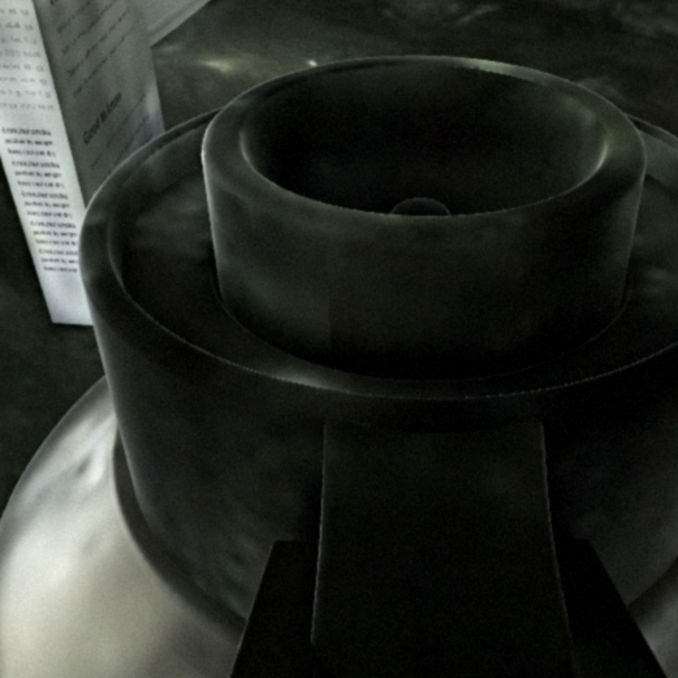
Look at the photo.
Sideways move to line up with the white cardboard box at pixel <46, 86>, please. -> 123 millimeters to the left.
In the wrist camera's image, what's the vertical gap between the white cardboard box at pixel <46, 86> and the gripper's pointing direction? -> 93 millimeters up.
